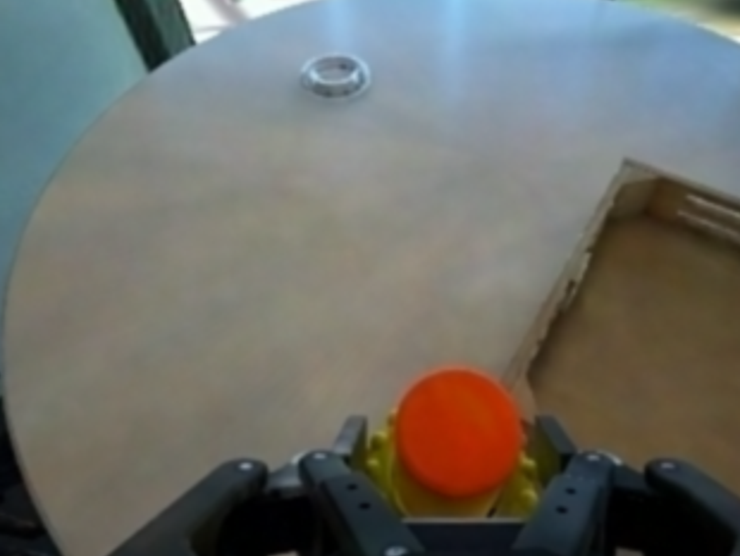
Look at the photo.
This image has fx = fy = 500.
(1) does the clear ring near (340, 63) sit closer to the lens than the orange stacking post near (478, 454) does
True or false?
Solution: False.
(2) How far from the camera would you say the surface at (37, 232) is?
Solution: 49.2 cm.
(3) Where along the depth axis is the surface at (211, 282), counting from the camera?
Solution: 44.1 cm.
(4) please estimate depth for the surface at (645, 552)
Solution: 12.7 cm.
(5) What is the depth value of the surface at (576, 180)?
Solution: 47.9 cm.
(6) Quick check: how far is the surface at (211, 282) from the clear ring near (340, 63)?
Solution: 33.1 cm.
